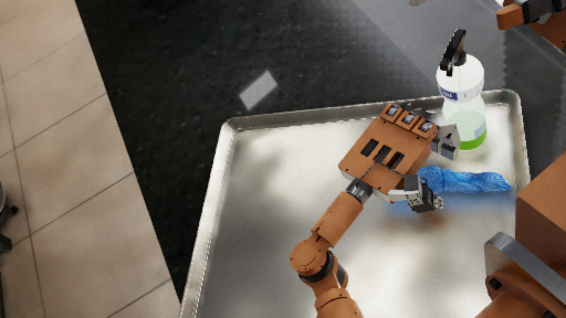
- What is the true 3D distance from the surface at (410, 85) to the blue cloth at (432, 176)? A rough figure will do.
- About 30 centimeters, straight-line.
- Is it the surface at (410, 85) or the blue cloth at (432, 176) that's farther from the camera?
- It would be the surface at (410, 85).
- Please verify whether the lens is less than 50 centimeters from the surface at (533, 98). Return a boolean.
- False
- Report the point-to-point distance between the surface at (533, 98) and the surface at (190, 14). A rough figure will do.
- About 102 centimeters.
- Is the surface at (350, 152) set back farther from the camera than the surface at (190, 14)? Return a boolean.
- False
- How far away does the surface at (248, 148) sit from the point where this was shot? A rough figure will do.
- It's about 135 centimeters away.
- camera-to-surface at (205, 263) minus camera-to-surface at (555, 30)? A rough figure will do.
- About 30 centimeters further away.
